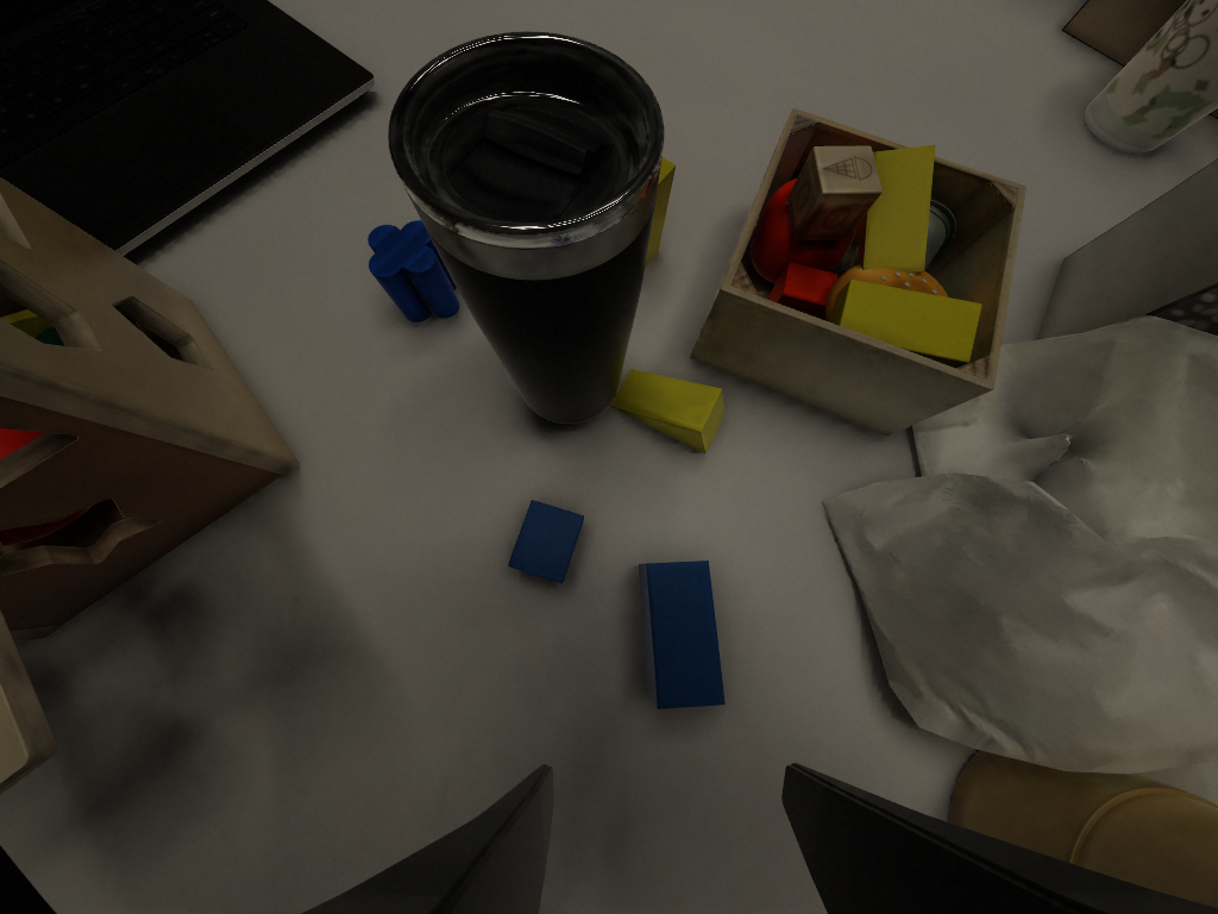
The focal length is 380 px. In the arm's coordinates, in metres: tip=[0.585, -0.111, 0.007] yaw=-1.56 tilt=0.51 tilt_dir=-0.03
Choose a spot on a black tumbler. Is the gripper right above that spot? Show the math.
Black tumbler: pixel (575, 299)
Spot straight below the gripper: (632, 668)
Offset right in the picture ~ -0.025 m
Offset up in the picture ~ 0.125 m
Picture right, in the arm's axes = (cos(yaw), sin(yaw)) = (cos(-1.56), sin(-1.56)) = (0.011, -1.000)
Picture up, in the arm's axes = (-sin(yaw), cos(yaw)) = (1.000, 0.011)
Move = offset right * picture right + offset up * picture up = -0.025 * (0.011, -1.000) + 0.125 * (1.000, 0.011) = (0.125, 0.026) m
Goal = tip + move = (0.585, -0.111) + (0.125, 0.026) = (0.710, -0.085) m
Distance to move = sqrt(0.125**2 + 0.026**2) = 0.128 m
Lined up (within 0.02 m)? 0.128 >= 0.02, so no
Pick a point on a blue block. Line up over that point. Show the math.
Blue block: pixel (675, 608)
Spot straight below the gripper: (632, 668)
Offset right in the picture ~ 0.017 m
Offset up in the picture ~ 0.031 m
Picture right, in the arm's axes = (cos(yaw), sin(yaw)) = (cos(-1.56), sin(-1.56)) = (0.011, -1.000)
Picture up, in the arm's axes = (-sin(yaw), cos(yaw)) = (1.000, 0.011)
Move = offset right * picture right + offset up * picture up = 0.017 * (0.011, -1.000) + 0.031 * (1.000, 0.011) = (0.031, -0.017) m
Goal = tip + move = (0.585, -0.111) + (0.031, -0.017) = (0.616, -0.128) m
Distance to move = sqrt(0.031**2 + (-0.017)**2) = 0.035 m
Already lined up (within 0.02 m)? 0.035 >= 0.02, so no
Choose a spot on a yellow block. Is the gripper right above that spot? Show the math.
Yellow block: pixel (696, 405)
Spot straight below the gripper: (632, 668)
Offset right in the picture ~ 0.035 m
Offset up in the picture ~ 0.134 m
Picture right, in the arm's axes = (cos(yaw), sin(yaw)) = (cos(-1.56), sin(-1.56)) = (0.011, -1.000)
Picture up, in the arm's axes = (-sin(yaw), cos(yaw)) = (1.000, 0.011)
Move = offset right * picture right + offset up * picture up = 0.035 * (0.011, -1.000) + 0.134 * (1.000, 0.011) = (0.134, -0.034) m
Goal = tip + move = (0.585, -0.111) + (0.134, -0.034) = (0.719, -0.145) m
Distance to move = sqrt(0.134**2 + (-0.034)**2) = 0.138 m
Lined up (within 0.02 m)? 0.138 >= 0.02, so no
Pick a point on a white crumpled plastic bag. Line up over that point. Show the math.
White crumpled plastic bag: pixel (1019, 675)
Spot straight below the gripper: (632, 668)
Offset right in the picture ~ 0.152 m
Offset up in the picture ~ 0.007 m
Picture right, in the arm's axes = (cos(yaw), sin(yaw)) = (cos(-1.56), sin(-1.56)) = (0.011, -1.000)
Picture up, in the arm's axes = (-sin(yaw), cos(yaw)) = (1.000, 0.011)
Move = offset right * picture right + offset up * picture up = 0.152 * (0.011, -1.000) + 0.007 * (1.000, 0.011) = (0.009, -0.152) m
Goal = tip + move = (0.585, -0.111) + (0.009, -0.152) = (0.594, -0.263) m
Distance to move = sqrt(0.009**2 + (-0.152)**2) = 0.152 m
Already lined up (within 0.02 m)? 0.152 >= 0.02, so no
